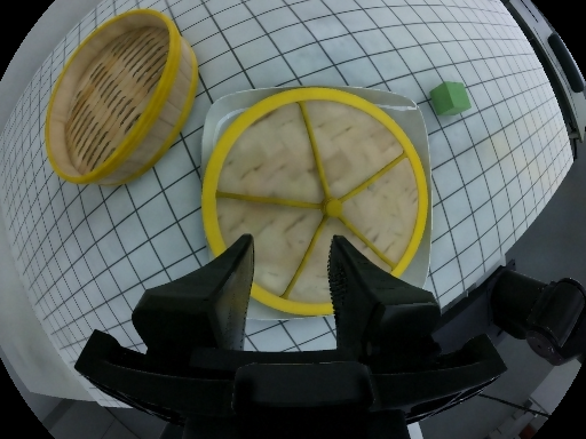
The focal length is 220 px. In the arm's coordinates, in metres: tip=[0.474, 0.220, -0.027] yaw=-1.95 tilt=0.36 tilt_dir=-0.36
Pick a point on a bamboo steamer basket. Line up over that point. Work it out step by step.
Bamboo steamer basket: pixel (176, 93)
Spot straight below the gripper: (290, 231)
Error right in the image ≈ -0.116 m
Error up in the image ≈ 0.129 m
Image right, in the arm's axes = (cos(yaw), sin(yaw)) = (cos(-1.95), sin(-1.95)) = (-0.370, -0.929)
Image up, in the arm's axes = (-sin(yaw), cos(yaw)) = (0.929, -0.370)
Move = error right × image right + error up × image up = -0.116 × (-0.370, -0.929) + 0.129 × (0.929, -0.370) = (0.163, 0.060) m
Target = tip + move = (0.474, 0.220) + (0.163, 0.060) = (0.637, 0.280) m
Distance to move = √(0.163² + 0.060²) = 0.174 m
Lined up before moving (within 0.02 m)? 0.174 ≥ 0.02, so no
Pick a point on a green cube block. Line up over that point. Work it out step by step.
Green cube block: pixel (449, 103)
Spot straight below the gripper: (290, 231)
Error right in the image ≈ 0.176 m
Error up in the image ≈ 0.147 m
Image right, in the arm's axes = (cos(yaw), sin(yaw)) = (cos(-1.95), sin(-1.95)) = (-0.370, -0.929)
Image up, in the arm's axes = (-sin(yaw), cos(yaw)) = (0.929, -0.370)
Move = error right × image right + error up × image up = 0.176 × (-0.370, -0.929) + 0.147 × (0.929, -0.370) = (0.071, -0.218) m
Target = tip + move = (0.474, 0.220) + (0.071, -0.218) = (0.545, 0.002) m
Distance to move = √(0.071² + (-0.218)²) = 0.229 m
Lined up before moving (within 0.02 m)? 0.229 ≥ 0.02, so no
